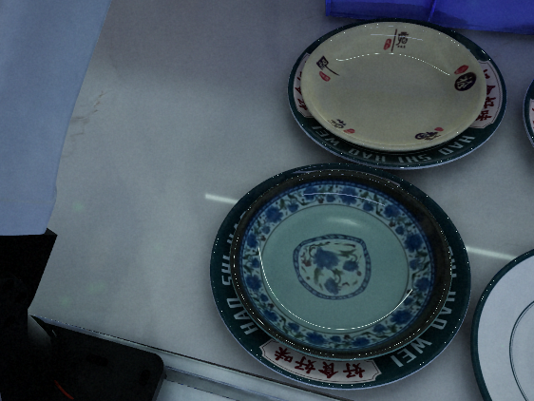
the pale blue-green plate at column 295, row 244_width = 15.1 centimeters.
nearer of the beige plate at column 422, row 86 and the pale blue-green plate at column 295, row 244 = The pale blue-green plate.
